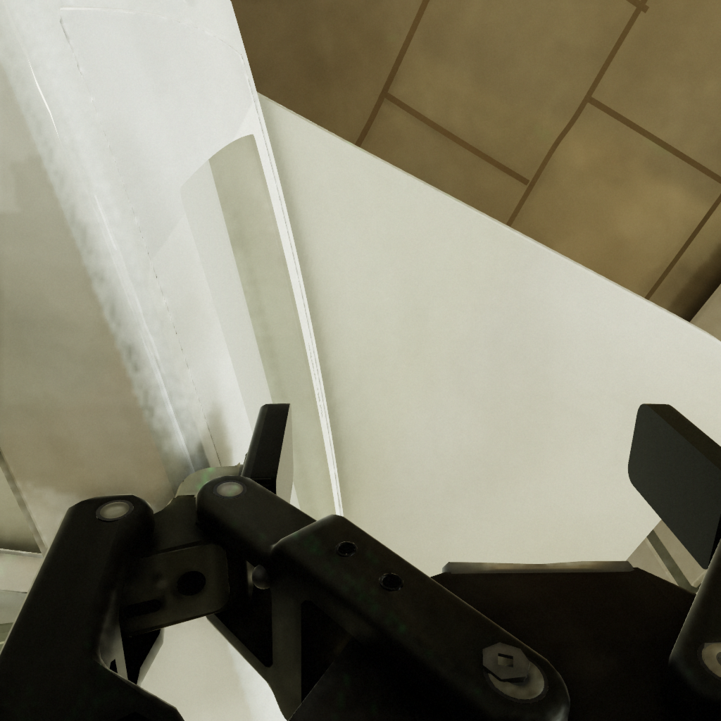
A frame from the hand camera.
Between the point at (617,483) and the point at (707,511), the one more in the foreground is the point at (707,511).
The camera sees the point at (688,265) at a depth of 48.1 inches.
The additional distance from the camera to the point at (554,237), beyond the point at (386,720), is 44.1 inches.
